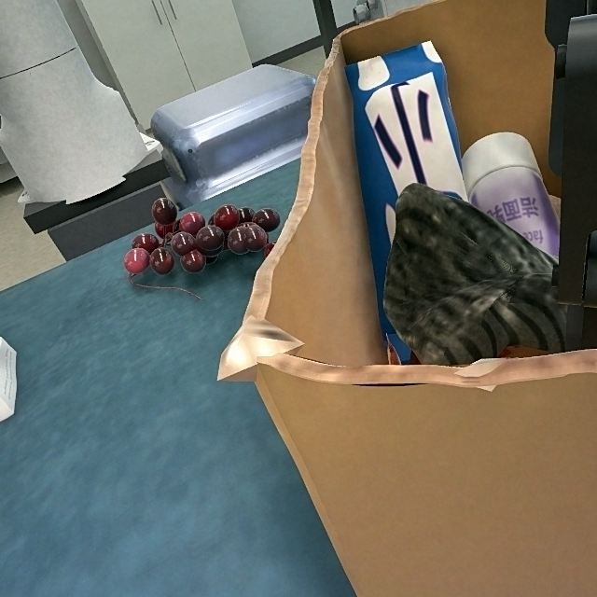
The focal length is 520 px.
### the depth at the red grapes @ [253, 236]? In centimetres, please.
37.4

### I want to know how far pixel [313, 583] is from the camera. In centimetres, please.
21.0

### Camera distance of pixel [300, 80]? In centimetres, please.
69.3

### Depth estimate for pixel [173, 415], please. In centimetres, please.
30.7

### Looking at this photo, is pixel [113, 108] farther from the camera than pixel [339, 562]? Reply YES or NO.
YES

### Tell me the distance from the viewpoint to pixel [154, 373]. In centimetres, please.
34.2

